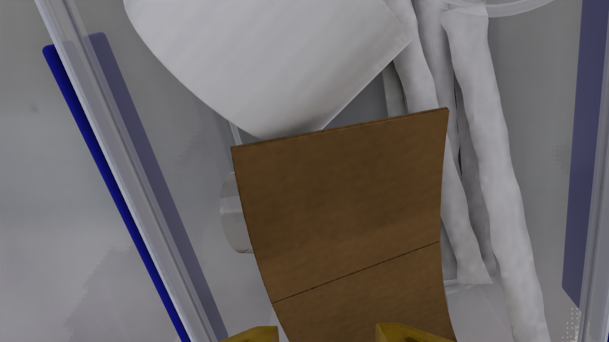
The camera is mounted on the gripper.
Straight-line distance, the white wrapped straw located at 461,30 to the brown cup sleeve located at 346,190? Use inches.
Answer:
I'd say 2.5 in.
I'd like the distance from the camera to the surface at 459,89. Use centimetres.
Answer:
13.9 cm or so.
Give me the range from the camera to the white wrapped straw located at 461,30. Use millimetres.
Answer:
Depth: 126 mm.
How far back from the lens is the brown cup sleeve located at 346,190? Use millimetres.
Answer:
Around 109 mm.
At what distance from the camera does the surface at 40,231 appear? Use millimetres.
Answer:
Depth: 187 mm.
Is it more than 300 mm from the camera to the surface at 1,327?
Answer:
no
